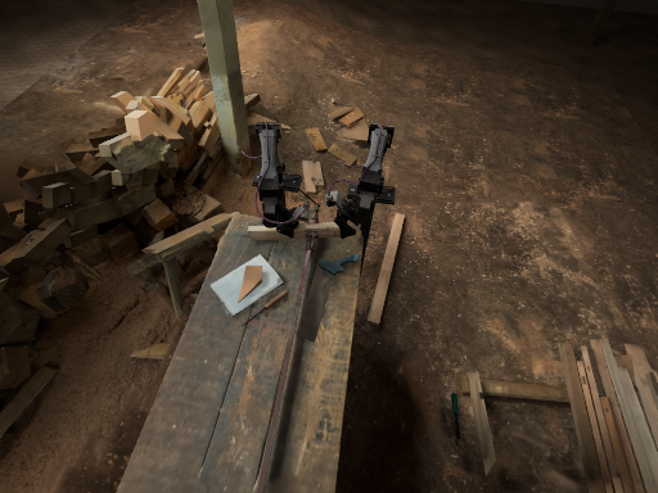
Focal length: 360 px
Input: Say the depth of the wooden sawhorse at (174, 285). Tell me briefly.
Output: It's 1.76 m away.
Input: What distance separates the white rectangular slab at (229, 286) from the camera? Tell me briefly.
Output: Roughly 1.40 m from the viewpoint.
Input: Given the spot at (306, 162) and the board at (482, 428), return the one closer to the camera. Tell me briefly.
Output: The board at (482, 428), I think.
